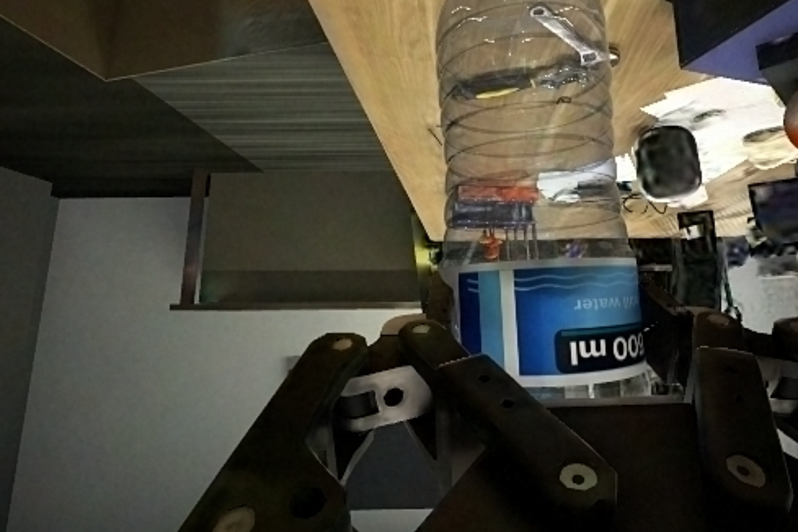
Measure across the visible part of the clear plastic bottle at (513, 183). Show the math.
Physical size ~ 5.5 cm
Opposite edges: (445, 192), (616, 172)
Size in pixels = sqrt((616 - 445)**2 + (192 - 172)**2) = 172 px
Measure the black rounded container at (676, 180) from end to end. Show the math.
Physical size ~ 11.7 cm
Opposite edges: (660, 125), (673, 200)
Size in pixels = sqrt((673 - 660)**2 + (200 - 125)**2) = 76 px
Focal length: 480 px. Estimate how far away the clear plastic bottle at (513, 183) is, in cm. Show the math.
Distance = focal length * physical size / size in pixels = 480 * 5.5 / 172 = 15.3 cm
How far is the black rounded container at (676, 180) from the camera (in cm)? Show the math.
Distance = focal length * physical size / size in pixels = 480 * 11.7 / 76 = 73.9 cm
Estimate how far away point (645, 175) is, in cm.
75.1
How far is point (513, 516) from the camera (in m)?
0.07
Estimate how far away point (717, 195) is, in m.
1.23
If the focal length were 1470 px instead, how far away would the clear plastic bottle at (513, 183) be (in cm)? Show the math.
Distance = focal length * physical size / size in pixels = 1470 * 5.5 / 172 = 47.0 cm
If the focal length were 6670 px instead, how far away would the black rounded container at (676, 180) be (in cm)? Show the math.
Distance = focal length * physical size / size in pixels = 6670 * 11.7 / 76 = 1026.8 cm
